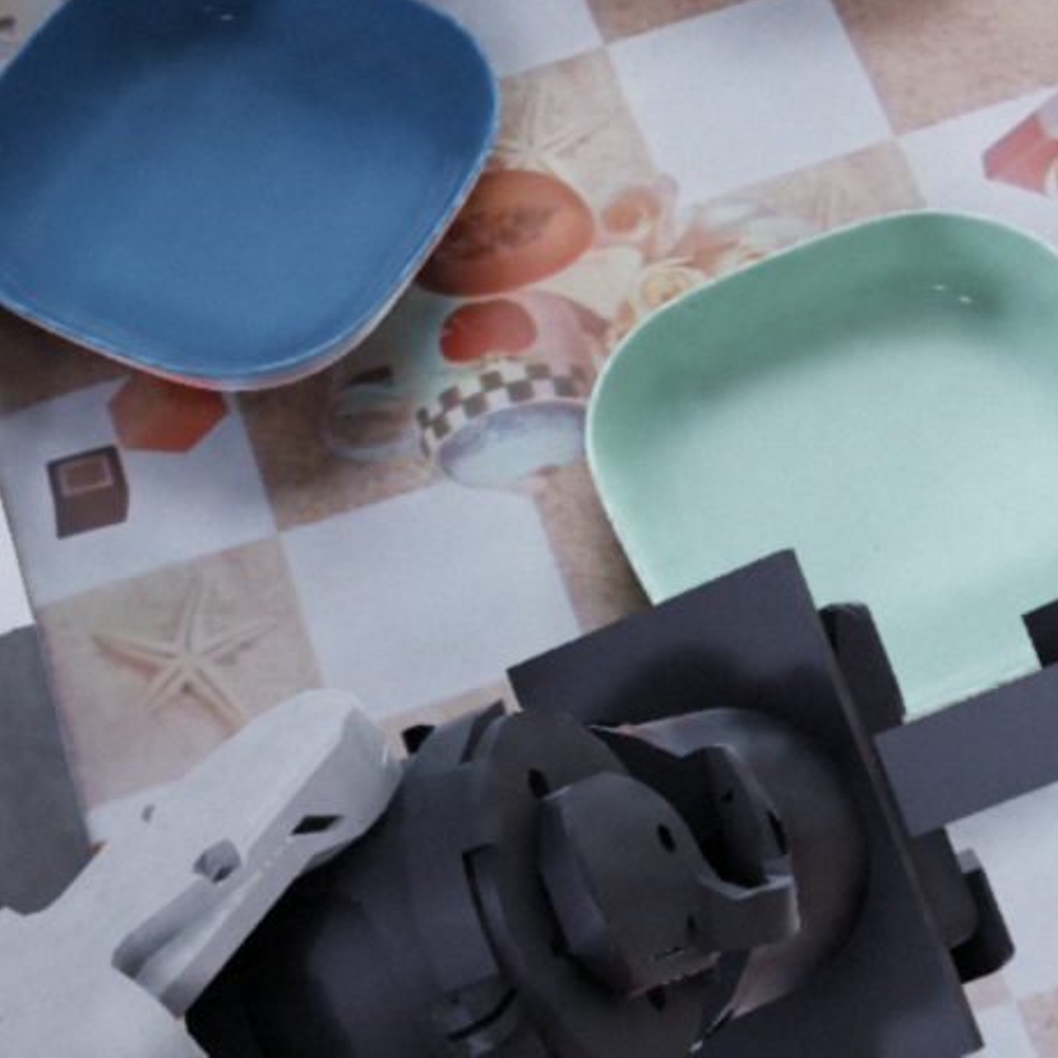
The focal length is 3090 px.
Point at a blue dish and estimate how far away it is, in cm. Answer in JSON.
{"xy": [294, 172], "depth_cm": 88.6}
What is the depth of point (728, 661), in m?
0.599
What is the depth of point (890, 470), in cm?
81.5
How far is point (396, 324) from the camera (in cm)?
86.1
